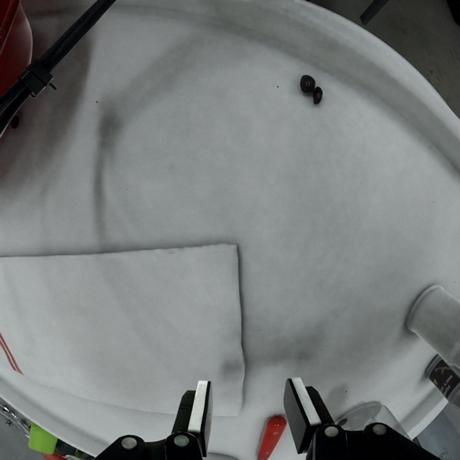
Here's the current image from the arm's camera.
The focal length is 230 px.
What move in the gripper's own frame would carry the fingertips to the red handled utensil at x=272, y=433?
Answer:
Right: 2.6 cm / down: 8.6 cm / forward: 3.8 cm
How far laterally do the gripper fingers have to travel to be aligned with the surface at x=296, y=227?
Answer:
Right: 2.3 cm
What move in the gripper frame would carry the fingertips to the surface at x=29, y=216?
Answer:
Left: 14.0 cm / up: 9.5 cm / forward: 1.2 cm
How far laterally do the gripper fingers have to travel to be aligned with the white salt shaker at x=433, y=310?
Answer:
Right: 12.5 cm
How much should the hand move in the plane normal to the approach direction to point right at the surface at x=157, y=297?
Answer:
Left: 4.9 cm / up: 4.9 cm
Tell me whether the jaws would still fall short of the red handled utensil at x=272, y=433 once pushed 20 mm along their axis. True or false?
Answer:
True
